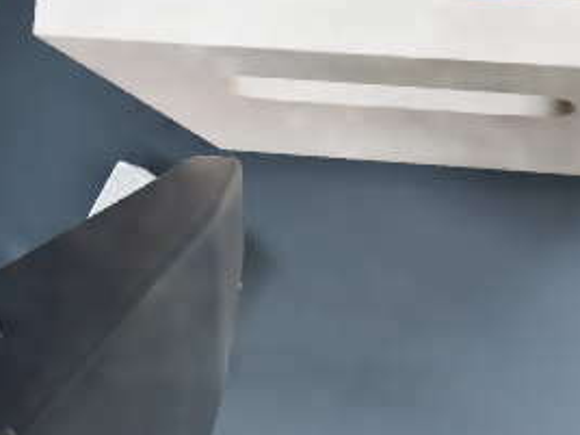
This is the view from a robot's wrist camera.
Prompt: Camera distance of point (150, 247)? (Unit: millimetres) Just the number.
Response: 88

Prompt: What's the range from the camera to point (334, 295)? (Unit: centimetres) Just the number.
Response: 36.7

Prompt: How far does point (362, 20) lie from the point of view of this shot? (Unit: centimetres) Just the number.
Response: 22.6

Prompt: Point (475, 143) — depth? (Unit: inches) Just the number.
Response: 12.4

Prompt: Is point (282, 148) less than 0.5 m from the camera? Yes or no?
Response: Yes

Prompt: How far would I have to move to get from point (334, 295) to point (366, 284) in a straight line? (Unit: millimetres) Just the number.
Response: 10

